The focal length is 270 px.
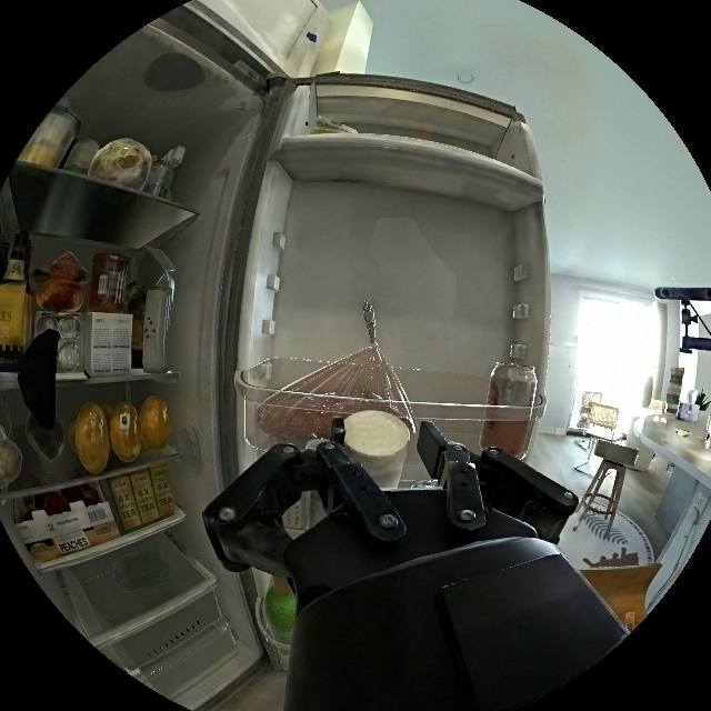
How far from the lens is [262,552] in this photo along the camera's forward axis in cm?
6.1

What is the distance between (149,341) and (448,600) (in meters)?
0.550

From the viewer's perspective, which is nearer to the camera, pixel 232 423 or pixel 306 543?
pixel 306 543

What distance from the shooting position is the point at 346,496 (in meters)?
0.082

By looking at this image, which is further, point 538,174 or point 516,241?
point 516,241

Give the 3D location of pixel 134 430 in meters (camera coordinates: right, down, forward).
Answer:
(-0.403, 0.137, 0.363)

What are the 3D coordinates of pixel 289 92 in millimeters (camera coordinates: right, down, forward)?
(-121, -480, 315)

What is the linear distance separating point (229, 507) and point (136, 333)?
1.806ft

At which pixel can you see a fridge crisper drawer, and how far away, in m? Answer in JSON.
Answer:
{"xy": [206, 604], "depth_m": 0.417}

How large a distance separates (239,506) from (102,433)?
1.480 ft

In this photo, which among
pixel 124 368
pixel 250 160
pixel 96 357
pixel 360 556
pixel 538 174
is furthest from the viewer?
pixel 250 160

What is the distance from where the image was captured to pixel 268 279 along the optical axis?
341 mm

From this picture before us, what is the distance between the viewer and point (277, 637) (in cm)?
26.2

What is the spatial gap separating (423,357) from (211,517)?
1.182 ft

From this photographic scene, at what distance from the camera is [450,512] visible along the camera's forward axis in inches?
2.85

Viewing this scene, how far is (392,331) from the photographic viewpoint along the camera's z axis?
1.267 feet

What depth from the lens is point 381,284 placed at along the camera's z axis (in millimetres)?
381

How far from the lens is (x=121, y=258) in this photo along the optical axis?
0.339 meters

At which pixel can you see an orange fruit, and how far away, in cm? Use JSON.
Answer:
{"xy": [129, 423], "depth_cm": 35.4}
